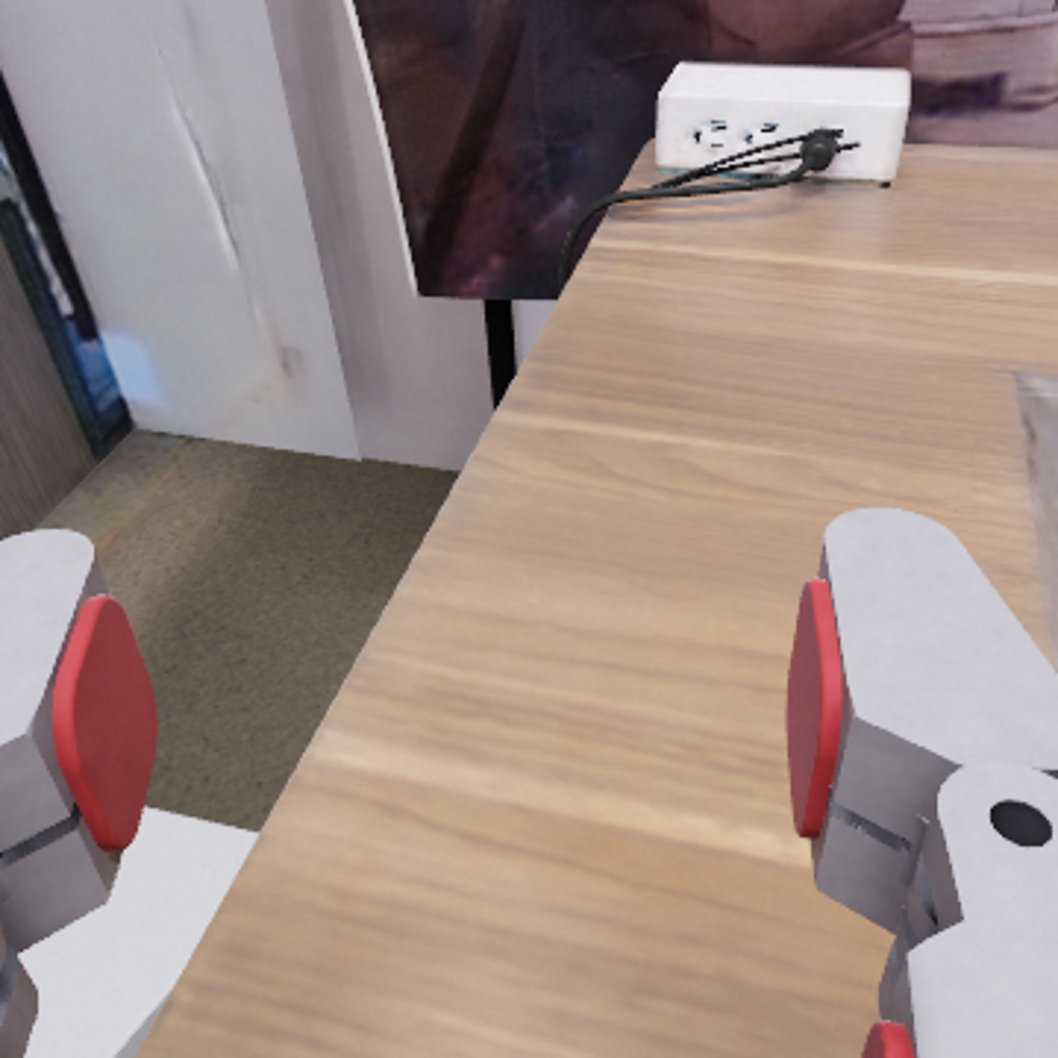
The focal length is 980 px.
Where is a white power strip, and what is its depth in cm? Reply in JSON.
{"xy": [753, 116], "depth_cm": 56.5}
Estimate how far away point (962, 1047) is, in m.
0.082
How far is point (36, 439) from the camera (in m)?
1.727
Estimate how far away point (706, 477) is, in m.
0.374
